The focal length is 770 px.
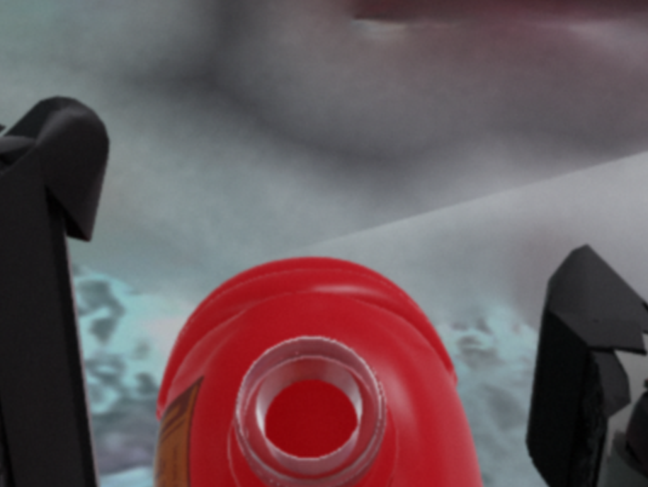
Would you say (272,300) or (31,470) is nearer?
(31,470)

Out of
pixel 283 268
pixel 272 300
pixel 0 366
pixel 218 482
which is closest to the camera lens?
pixel 0 366

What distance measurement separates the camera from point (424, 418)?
0.15m

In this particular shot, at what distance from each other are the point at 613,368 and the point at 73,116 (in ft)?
0.21

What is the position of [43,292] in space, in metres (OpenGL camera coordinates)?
(-0.031, -0.005, -0.084)

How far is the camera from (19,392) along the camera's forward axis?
0.261ft

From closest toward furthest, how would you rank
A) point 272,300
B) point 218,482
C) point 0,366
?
point 0,366
point 218,482
point 272,300

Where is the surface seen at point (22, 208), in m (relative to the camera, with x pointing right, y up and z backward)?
(-0.031, 0.004, -0.079)

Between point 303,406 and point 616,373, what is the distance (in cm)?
7.4

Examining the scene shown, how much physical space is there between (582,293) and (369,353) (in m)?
0.07

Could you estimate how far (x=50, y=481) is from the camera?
8.8 centimetres

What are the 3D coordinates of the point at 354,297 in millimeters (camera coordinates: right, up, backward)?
(7, -13, -179)

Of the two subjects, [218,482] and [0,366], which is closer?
[0,366]

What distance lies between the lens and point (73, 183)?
8.6 centimetres

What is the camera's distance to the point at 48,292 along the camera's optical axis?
0.281ft

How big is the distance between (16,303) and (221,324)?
0.322 ft

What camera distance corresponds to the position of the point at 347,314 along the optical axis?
0.539ft

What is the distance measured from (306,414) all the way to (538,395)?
0.06 meters

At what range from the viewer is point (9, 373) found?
7.7 cm

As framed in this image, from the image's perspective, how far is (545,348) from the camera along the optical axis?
93mm

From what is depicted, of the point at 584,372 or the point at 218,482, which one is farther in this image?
the point at 218,482

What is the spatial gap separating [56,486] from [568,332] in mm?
62

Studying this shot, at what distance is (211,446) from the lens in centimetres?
14.9
